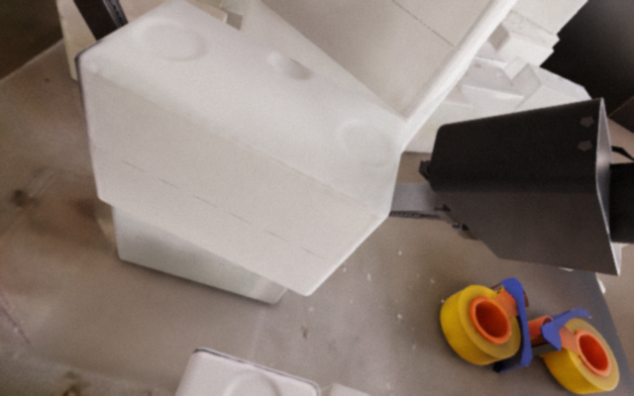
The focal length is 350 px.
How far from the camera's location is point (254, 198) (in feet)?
0.842

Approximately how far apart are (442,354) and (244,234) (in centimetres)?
42.7

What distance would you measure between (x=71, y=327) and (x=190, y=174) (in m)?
0.291

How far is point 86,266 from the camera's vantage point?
0.446m

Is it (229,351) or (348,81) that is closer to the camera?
(348,81)

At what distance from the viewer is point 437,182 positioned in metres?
0.190

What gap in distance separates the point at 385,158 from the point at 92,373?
1.283 feet

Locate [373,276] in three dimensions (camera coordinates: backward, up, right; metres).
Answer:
(-0.594, -0.133, 0.096)

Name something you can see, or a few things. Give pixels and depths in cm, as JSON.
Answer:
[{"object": "tape dispenser", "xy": [486, 305], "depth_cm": 58.5}, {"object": "white box", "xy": [216, 235], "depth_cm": 30.8}]

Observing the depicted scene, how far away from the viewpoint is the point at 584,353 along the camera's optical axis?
24.89 inches

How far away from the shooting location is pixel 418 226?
27.62 inches

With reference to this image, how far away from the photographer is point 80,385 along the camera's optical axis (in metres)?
0.377

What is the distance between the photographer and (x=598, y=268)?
227 mm

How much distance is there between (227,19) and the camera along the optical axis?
2.079 feet

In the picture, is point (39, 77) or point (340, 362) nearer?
point (340, 362)

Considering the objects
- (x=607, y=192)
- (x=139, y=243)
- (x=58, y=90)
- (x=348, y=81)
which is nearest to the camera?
(x=607, y=192)

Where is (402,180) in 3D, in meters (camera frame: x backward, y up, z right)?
(-0.765, 0.038, 0.186)

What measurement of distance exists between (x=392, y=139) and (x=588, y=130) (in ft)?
0.484
